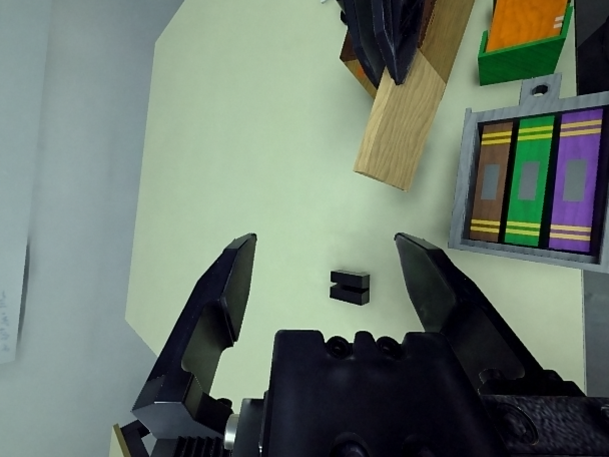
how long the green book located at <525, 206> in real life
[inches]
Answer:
3.3 inches.
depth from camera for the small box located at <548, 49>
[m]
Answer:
0.171 metres.
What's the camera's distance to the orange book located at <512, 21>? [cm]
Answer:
18.1 centimetres.
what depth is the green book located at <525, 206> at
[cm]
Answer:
14.9 centimetres.
